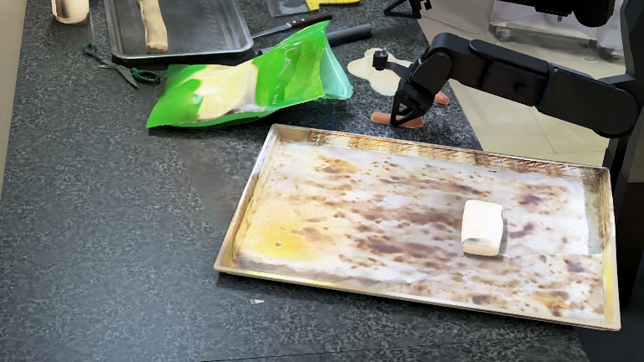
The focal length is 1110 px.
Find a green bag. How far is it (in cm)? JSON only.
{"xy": [212, 99], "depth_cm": 207.3}
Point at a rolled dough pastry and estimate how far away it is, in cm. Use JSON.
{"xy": [488, 237], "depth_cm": 180.9}
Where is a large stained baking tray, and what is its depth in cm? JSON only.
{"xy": [357, 212], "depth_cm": 189.2}
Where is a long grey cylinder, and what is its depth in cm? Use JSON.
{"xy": [360, 32], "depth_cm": 242.0}
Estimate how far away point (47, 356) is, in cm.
157.5
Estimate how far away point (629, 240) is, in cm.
253.0
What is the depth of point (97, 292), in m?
1.695
